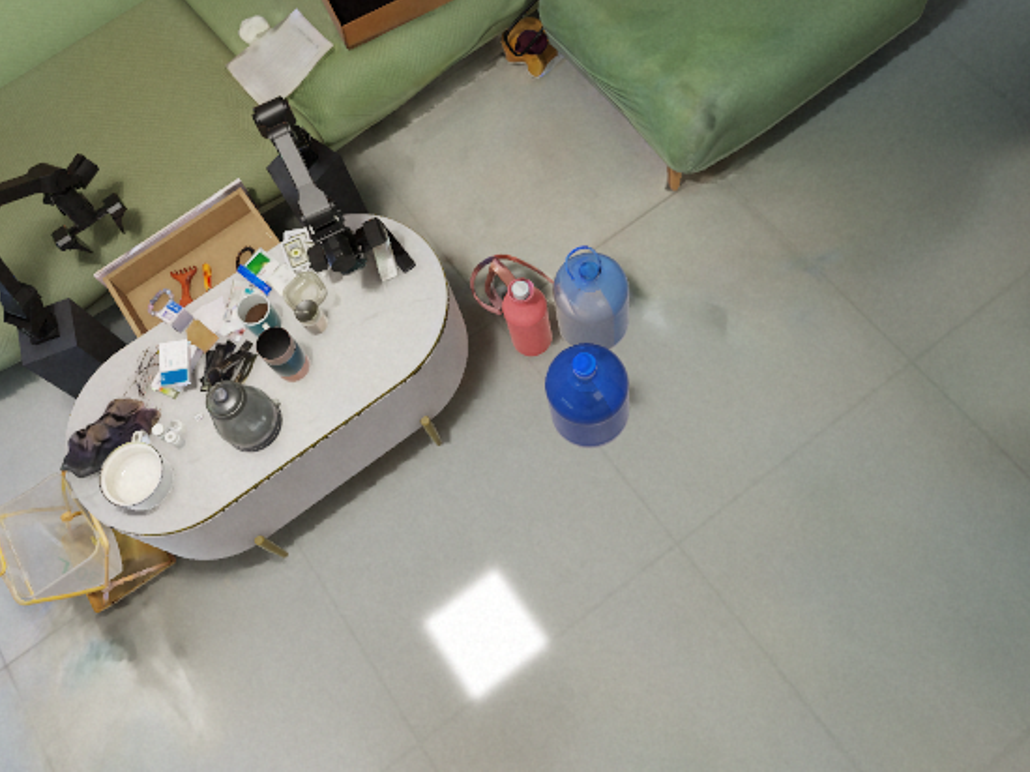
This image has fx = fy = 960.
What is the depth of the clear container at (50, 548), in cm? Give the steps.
Real size ≈ 26.8 cm
Edge pixels: (26, 491), (70, 593)
Size in pixels = √((70 - 26)² + (593 - 491)²) = 111 px
Depth = focal length × real size / size in pixels = 960 × 26.8 / 111 = 231.8 cm
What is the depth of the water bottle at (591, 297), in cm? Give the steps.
Real size ≈ 18.9 cm
Edge pixels: (554, 297), (629, 297)
Size in pixels = 629 - 554 = 75 px
Depth = focal length × real size / size in pixels = 960 × 18.9 / 75 = 241.9 cm
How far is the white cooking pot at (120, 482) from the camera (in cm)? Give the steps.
Real size ≈ 14.8 cm
Edge pixels: (108, 500), (162, 455)
Size in pixels = √((162 - 108)² + (500 - 455)²) = 70 px
Depth = focal length × real size / size in pixels = 960 × 14.8 / 70 = 203.0 cm
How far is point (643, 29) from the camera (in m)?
2.62
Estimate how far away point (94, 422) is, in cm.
226.1
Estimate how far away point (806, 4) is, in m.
2.58
